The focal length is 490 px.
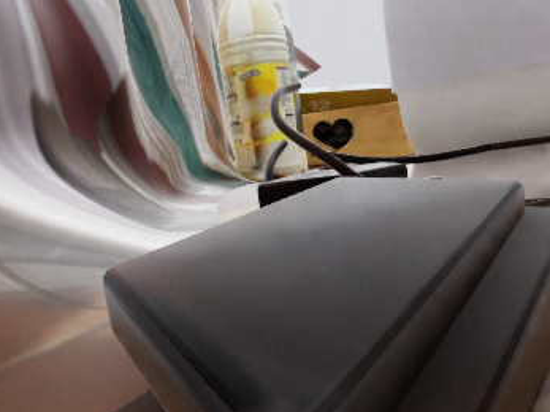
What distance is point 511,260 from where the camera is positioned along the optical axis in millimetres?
72

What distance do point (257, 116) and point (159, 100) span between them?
0.20 metres

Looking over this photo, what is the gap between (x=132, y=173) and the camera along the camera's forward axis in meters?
0.31

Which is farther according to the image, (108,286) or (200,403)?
(108,286)

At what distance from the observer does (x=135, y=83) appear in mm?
369

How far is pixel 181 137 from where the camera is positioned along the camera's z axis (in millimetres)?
440

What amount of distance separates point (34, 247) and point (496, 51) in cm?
18.2

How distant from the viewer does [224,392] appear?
1.39 inches

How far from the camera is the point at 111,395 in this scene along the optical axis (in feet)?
0.23

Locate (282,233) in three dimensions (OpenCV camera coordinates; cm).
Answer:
(0.1, 0.4, 7.0)

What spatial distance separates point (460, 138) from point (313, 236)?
0.17 metres

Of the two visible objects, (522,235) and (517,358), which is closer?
(517,358)

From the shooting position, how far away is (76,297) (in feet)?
0.39

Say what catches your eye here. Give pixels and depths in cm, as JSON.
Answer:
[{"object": "black box", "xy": [397, 346], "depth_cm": 4.3}, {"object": "printed carton", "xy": [308, 100], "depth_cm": 76.9}]

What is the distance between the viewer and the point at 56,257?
0.478 ft

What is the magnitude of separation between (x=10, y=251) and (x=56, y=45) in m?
0.13

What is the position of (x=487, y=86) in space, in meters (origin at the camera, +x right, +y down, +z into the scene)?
(0.086, -0.047, 0.205)
